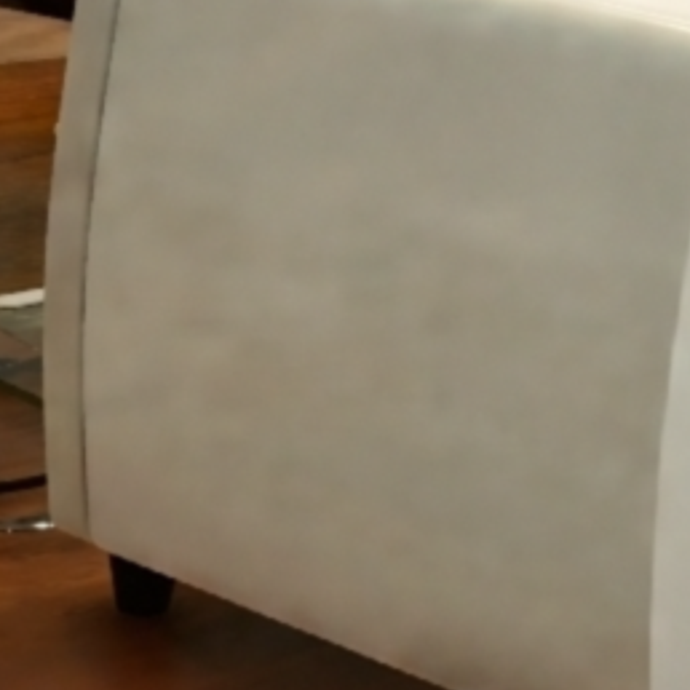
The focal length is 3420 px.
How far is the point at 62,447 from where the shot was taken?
959 mm

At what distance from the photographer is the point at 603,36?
803 mm

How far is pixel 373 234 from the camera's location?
85.6cm

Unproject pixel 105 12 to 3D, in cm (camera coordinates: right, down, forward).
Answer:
(-6.5, -9.0, 92.5)

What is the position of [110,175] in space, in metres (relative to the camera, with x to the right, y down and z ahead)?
(-0.063, -0.046, 0.926)

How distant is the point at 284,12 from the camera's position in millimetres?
877

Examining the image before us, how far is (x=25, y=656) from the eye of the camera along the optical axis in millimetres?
939

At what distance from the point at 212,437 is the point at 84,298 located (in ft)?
0.197

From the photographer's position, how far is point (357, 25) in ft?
2.819

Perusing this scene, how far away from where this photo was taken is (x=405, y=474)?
858 millimetres

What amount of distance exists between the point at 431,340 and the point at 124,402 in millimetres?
123

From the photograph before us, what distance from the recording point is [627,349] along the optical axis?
799 mm

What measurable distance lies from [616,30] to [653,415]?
91 mm

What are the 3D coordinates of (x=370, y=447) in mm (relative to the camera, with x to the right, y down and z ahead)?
(6, 26, 866)

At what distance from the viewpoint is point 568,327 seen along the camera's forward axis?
0.812 metres
